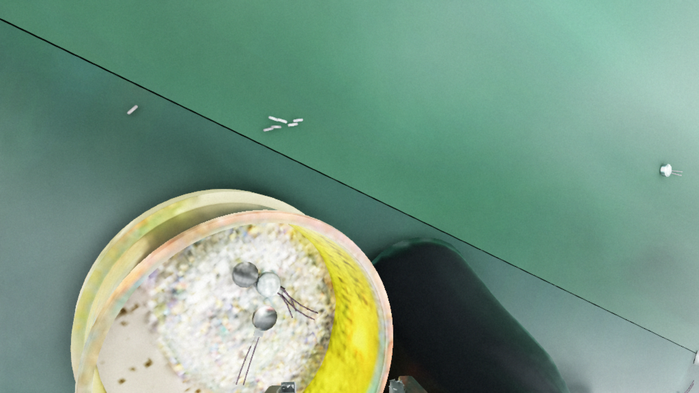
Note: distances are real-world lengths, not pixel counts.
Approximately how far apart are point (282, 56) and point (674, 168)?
0.889ft

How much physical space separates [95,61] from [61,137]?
0.02m

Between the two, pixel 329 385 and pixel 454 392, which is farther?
pixel 329 385

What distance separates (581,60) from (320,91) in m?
0.15

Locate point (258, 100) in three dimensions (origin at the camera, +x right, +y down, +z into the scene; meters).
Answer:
(-0.031, -0.033, 0.151)

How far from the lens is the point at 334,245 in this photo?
0.13 meters

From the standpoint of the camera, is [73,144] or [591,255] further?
[591,255]

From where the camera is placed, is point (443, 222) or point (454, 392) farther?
point (443, 222)

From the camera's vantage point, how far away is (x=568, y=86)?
230mm

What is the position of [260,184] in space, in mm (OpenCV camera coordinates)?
(-31, -4, 154)

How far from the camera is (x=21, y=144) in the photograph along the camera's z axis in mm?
120

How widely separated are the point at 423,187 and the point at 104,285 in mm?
124

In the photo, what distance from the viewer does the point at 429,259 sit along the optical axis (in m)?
0.17

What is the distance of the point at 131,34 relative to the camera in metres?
0.13

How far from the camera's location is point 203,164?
5.67 inches

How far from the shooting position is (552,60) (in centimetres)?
22.2

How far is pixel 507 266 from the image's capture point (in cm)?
21.9

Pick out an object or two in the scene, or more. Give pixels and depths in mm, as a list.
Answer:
- yellow round container (120, 266): 113 mm
- small grey disc (246, 277): 136 mm
